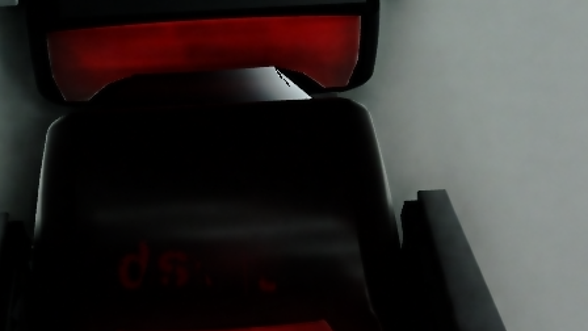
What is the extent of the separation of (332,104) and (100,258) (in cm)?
3.9

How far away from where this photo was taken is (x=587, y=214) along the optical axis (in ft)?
0.85

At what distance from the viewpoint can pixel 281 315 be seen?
22.1cm

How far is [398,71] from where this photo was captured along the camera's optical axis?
264 millimetres

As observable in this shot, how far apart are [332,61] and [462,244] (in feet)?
0.13

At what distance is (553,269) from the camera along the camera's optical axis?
0.26 meters

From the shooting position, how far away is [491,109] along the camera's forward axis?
0.26 metres

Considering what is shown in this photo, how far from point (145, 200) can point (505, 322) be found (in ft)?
0.20

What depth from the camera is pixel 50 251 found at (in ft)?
0.73

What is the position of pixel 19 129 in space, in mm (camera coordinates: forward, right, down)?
(259, -42, -5)

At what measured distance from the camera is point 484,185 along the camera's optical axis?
0.851 feet

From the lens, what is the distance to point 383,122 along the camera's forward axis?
0.859ft

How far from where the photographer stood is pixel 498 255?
0.841 ft

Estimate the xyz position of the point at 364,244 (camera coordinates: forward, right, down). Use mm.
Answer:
(224, 9, 10)

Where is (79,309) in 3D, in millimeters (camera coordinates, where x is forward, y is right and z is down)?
(220, -28, 18)
